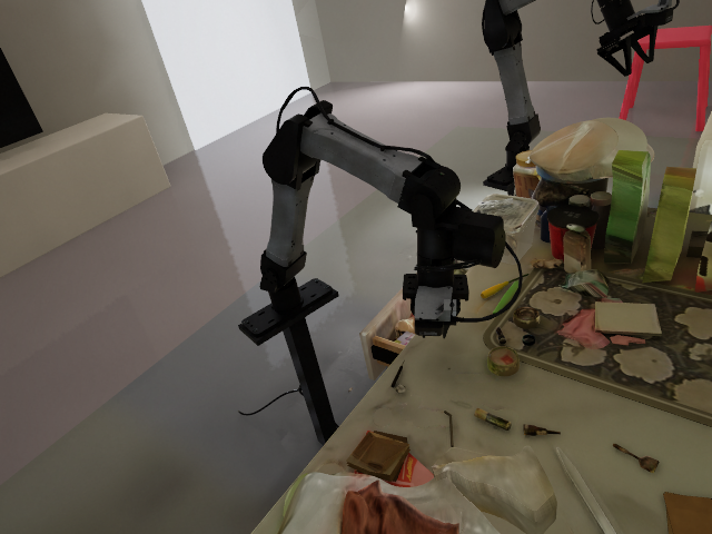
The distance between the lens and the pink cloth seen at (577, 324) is 917 millimetres.
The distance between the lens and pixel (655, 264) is 953 millimetres.
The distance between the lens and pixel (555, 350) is 881 millimetres.
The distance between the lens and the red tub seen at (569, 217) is 1061 millimetres.
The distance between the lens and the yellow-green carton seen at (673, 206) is 895 millimetres.
